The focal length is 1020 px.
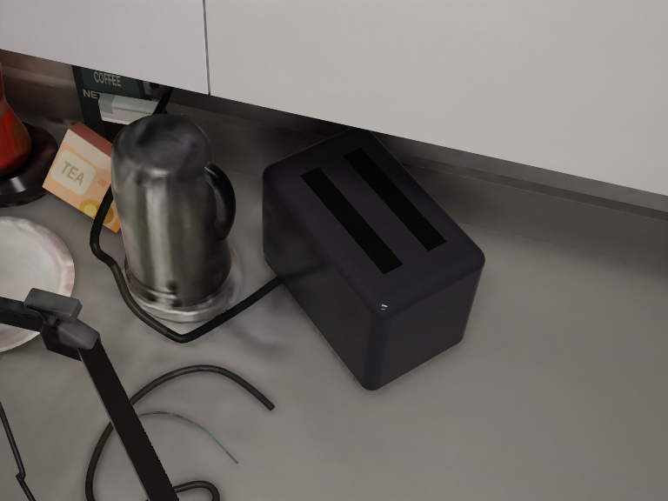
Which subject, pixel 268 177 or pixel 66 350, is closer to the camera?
pixel 66 350

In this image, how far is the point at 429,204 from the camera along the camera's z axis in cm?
125.5

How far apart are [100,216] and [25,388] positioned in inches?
9.41

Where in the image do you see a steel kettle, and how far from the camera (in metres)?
(177, 201), 1.203 metres

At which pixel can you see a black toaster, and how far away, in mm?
(413,282), 1182 mm

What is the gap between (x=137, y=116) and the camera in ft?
4.670

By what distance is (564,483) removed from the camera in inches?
49.24

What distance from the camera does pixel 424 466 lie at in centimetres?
125.4

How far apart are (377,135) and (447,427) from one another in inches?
16.38

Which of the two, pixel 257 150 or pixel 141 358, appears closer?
pixel 141 358

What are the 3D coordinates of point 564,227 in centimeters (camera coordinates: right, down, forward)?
(32.6, -3.3, 144.8)

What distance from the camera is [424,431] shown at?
1.283 metres

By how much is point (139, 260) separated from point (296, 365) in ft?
0.799

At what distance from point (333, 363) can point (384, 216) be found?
0.728ft

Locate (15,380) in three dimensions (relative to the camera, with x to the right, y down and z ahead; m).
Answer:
(-0.405, 0.165, 1.296)

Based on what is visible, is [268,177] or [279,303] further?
[279,303]

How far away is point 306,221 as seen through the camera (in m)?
1.235

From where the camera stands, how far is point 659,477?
1263mm

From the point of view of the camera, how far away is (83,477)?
1221 millimetres
